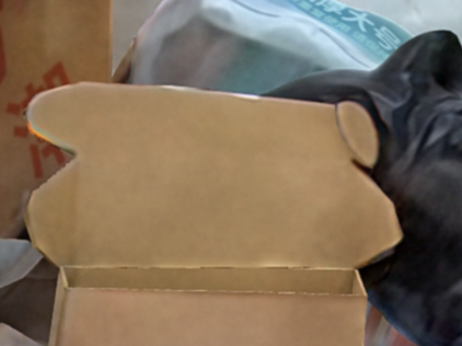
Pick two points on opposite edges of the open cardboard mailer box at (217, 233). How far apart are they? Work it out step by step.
True span: about 23.2 cm
Endpoints: (28, 232), (403, 234)
Apparent span = sqrt((403 - 28)^2 + (234 - 232)^2) = 375 px
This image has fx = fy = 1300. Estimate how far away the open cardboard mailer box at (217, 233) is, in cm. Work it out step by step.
Depth = focal length * true span / apparent span = 1300 * 23.2 / 375 = 80.4 cm
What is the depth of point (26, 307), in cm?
90.9
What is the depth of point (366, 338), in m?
0.86
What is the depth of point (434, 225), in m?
0.84
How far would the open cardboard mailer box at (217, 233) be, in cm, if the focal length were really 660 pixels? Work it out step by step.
Depth = focal length * true span / apparent span = 660 * 23.2 / 375 = 40.8 cm
